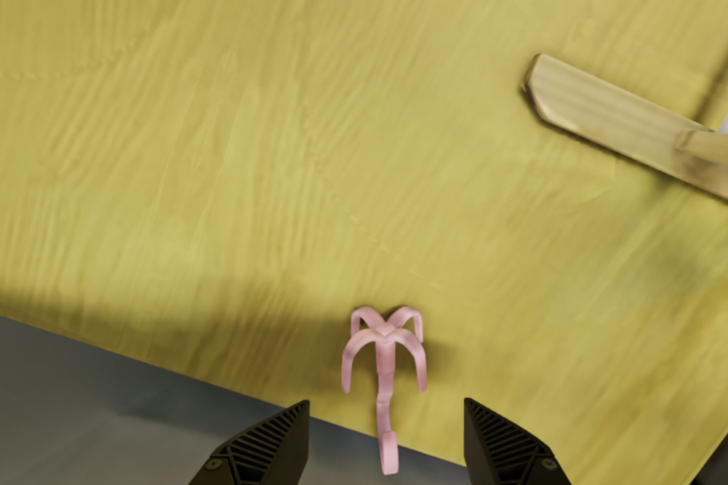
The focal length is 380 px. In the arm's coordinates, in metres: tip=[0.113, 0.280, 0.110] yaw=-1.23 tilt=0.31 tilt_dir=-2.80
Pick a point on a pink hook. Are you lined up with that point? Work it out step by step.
Pink hook: pixel (387, 442)
Going straight down, the gripper lands at: (390, 341)
Offset right in the image ≈ -0.001 m
Offset up in the image ≈ -0.070 m
Image right, in the arm's axes = (cos(yaw), sin(yaw)) = (cos(-1.23), sin(-1.23)) = (0.334, -0.942)
Image up, in the arm's axes = (-sin(yaw), cos(yaw)) = (0.942, 0.334)
Move = offset right × image right + offset up × image up = -0.001 × (0.334, -0.942) + (-0.070) × (0.942, 0.334) = (-0.066, -0.022) m
Target = tip + move = (0.113, 0.280) + (-0.066, -0.022) = (0.047, 0.258) m
Length of the move = √((-0.066)² + (-0.022)²) = 0.070 m
Lined up (within 0.02 m)? 0.070 ≥ 0.02, so no
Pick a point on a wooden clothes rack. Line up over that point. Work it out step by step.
Wooden clothes rack: pixel (676, 142)
Going straight down, the gripper lands at: (390, 341)
Offset right in the image ≈ 0.168 m
Offset up in the image ≈ 0.125 m
Image right, in the arm's axes = (cos(yaw), sin(yaw)) = (cos(-1.23), sin(-1.23)) = (0.334, -0.942)
Image up, in the arm's axes = (-sin(yaw), cos(yaw)) = (0.942, 0.334)
Move = offset right × image right + offset up × image up = 0.168 × (0.334, -0.942) + 0.125 × (0.942, 0.334) = (0.174, -0.117) m
Target = tip + move = (0.113, 0.280) + (0.174, -0.117) = (0.287, 0.163) m
Length of the move = √(0.174² + (-0.117)²) = 0.210 m
Already lined up (within 0.02 m)? 0.210 ≥ 0.02, so no
